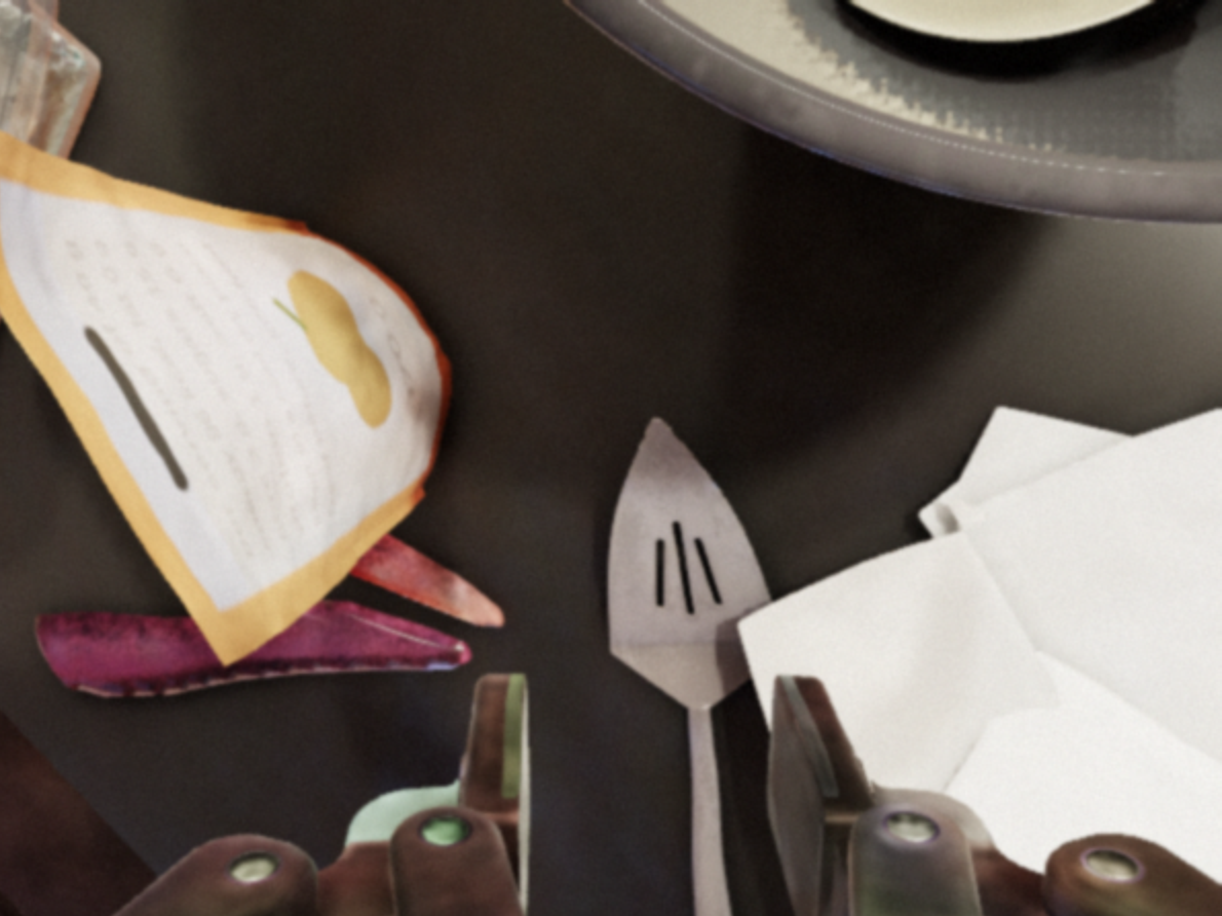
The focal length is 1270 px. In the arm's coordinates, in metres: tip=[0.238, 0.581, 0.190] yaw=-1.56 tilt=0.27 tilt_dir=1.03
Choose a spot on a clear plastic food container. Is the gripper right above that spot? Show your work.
Clear plastic food container: pixel (52, 111)
Going straight down, the gripper lands at: (786, 458)
Error right in the image ≈ -0.271 m
Error up in the image ≈ 0.126 m
Image right, in the arm's axes = (cos(yaw), sin(yaw)) = (cos(-1.56), sin(-1.56)) = (0.011, -1.000)
Image up, in the arm's axes = (-sin(yaw), cos(yaw)) = (1.000, 0.011)
Move = error right · image right + error up · image up = -0.271 · (0.011, -1.000) + 0.126 · (1.000, 0.011) = (0.123, 0.272) m
Goal = tip + move = (0.238, 0.581) + (0.123, 0.272) = (0.361, 0.853) m
Length of the move = √(0.123² + 0.272²) = 0.299 m
Lined up (within 0.02 m)? 0.299 ≥ 0.02, so no
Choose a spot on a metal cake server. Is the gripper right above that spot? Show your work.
Metal cake server: pixel (662, 473)
Going straight down, the gripper lands at: (786, 458)
Error right in the image ≈ -0.039 m
Error up in the image ≈ -0.002 m
Image right, in the arm's axes = (cos(yaw), sin(yaw)) = (cos(-1.56), sin(-1.56)) = (0.011, -1.000)
Image up, in the arm's axes = (-sin(yaw), cos(yaw)) = (1.000, 0.011)
Move = error right · image right + error up · image up = -0.039 · (0.011, -1.000) + (-0.002) · (1.000, 0.011) = (-0.002, 0.039) m
Goal = tip + move = (0.238, 0.581) + (-0.002, 0.039) = (0.236, 0.620) m
Length of the move = √((-0.002)² + 0.039²) = 0.039 m
Lined up (within 0.02 m)? 0.039 ≥ 0.02, so no
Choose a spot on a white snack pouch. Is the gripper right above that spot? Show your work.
White snack pouch: pixel (307, 399)
Going straight down, the gripper lands at: (786, 458)
Error right in the image ≈ -0.140 m
Error up in the image ≈ 0.028 m
Image right, in the arm's axes = (cos(yaw), sin(yaw)) = (cos(-1.56), sin(-1.56)) = (0.011, -1.000)
Image up, in the arm's axes = (-sin(yaw), cos(yaw)) = (1.000, 0.011)
Move = error right · image right + error up · image up = -0.140 · (0.011, -1.000) + 0.028 · (1.000, 0.011) = (0.026, 0.140) m
Goal = tip + move = (0.238, 0.581) + (0.026, 0.140) = (0.264, 0.721) m
Length of the move = √(0.026² + 0.140²) = 0.142 m
Lined up (within 0.02 m)? 0.142 ≥ 0.02, so no
